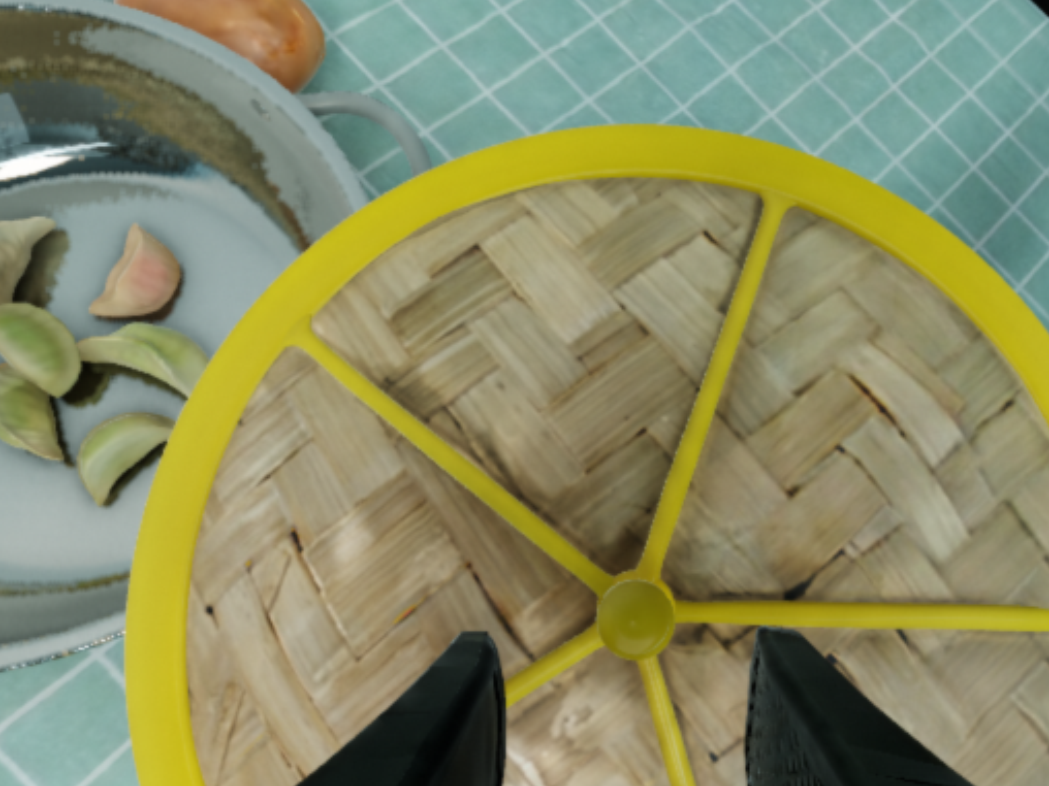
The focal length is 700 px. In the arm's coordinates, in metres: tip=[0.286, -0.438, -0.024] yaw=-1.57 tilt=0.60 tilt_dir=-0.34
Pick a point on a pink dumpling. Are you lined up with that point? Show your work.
Pink dumpling: pixel (122, 296)
Where the gripper would land if lowered vertically: (575, 672)
Offset right in the picture ~ -0.179 m
Offset up in the picture ~ 0.155 m
Picture right, in the arm's axes = (cos(yaw), sin(yaw)) = (cos(-1.57), sin(-1.57)) = (0.001, -1.000)
Picture up, in the arm's axes = (-sin(yaw), cos(yaw)) = (1.000, 0.001)
Move = offset right * picture right + offset up * picture up = -0.179 * (0.001, -1.000) + 0.155 * (1.000, 0.001) = (0.155, 0.179) m
Goal = tip + move = (0.286, -0.438) + (0.155, 0.179) = (0.441, -0.259) m
Distance to move = sqrt(0.155**2 + 0.179**2) = 0.237 m
Lined up (within 0.02 m)? 0.237 >= 0.02, so no
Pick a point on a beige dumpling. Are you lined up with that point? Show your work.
Beige dumpling: pixel (1, 246)
Where the gripper would land if lowered vertically: (575, 672)
Offset right in the picture ~ -0.228 m
Offset up in the picture ~ 0.171 m
Picture right, in the arm's axes = (cos(yaw), sin(yaw)) = (cos(-1.57), sin(-1.57)) = (0.001, -1.000)
Picture up, in the arm's axes = (-sin(yaw), cos(yaw)) = (1.000, 0.001)
Move = offset right * picture right + offset up * picture up = -0.228 * (0.001, -1.000) + 0.171 * (1.000, 0.001) = (0.171, 0.228) m
Goal = tip + move = (0.286, -0.438) + (0.171, 0.228) = (0.457, -0.210) m
Distance to move = sqrt(0.171**2 + 0.228**2) = 0.285 m
Lined up (within 0.02 m)? 0.285 >= 0.02, so no
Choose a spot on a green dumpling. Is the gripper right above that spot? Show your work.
Green dumpling: pixel (141, 341)
Where the gripper would land if lowered vertically: (575, 672)
Offset right in the picture ~ -0.160 m
Offset up in the picture ~ 0.127 m
Picture right, in the arm's axes = (cos(yaw), sin(yaw)) = (cos(-1.57), sin(-1.57)) = (0.001, -1.000)
Picture up, in the arm's axes = (-sin(yaw), cos(yaw)) = (1.000, 0.001)
Move = offset right * picture right + offset up * picture up = -0.160 * (0.001, -1.000) + 0.127 * (1.000, 0.001) = (0.127, 0.160) m
Goal = tip + move = (0.286, -0.438) + (0.127, 0.160) = (0.413, -0.278) m
Distance to move = sqrt(0.127**2 + 0.160**2) = 0.204 m
Lined up (within 0.02 m)? 0.204 >= 0.02, so no
